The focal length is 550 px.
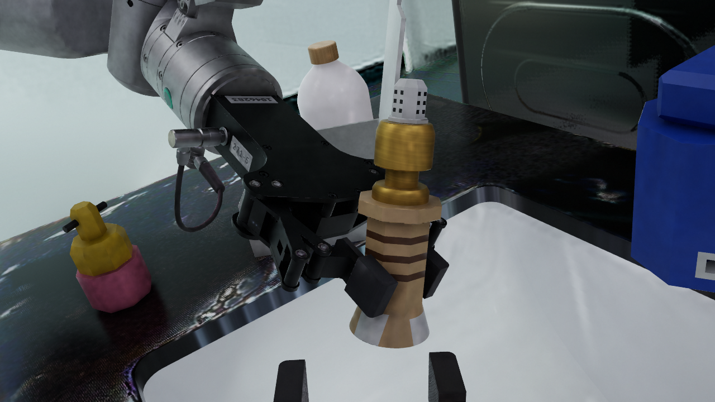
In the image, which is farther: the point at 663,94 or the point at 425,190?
the point at 425,190

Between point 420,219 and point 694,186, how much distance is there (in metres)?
0.09

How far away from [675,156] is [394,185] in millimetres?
101

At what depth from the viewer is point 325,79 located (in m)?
0.56

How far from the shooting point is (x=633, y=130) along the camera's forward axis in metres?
0.73

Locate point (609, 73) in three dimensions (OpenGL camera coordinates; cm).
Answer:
(32.8, 16.7, -72.2)

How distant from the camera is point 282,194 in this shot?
0.24 m

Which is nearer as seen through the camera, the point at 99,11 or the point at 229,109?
the point at 229,109

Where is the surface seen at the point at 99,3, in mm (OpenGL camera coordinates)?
(-190, 146, -409)

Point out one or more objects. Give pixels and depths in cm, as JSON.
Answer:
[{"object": "grey perforated cylinder", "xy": [409, 111], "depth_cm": 21.7}, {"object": "tan cylinder", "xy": [404, 242], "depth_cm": 22.3}]

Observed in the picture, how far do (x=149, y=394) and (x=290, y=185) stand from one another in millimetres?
193

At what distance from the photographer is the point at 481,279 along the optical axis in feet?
1.54

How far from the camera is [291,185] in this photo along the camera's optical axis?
0.25 meters

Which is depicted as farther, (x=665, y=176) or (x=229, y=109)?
(x=229, y=109)

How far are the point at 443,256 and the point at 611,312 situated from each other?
130 mm

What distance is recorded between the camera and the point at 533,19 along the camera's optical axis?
0.79 meters

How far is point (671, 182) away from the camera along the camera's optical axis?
165 millimetres

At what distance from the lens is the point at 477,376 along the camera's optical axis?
438 millimetres
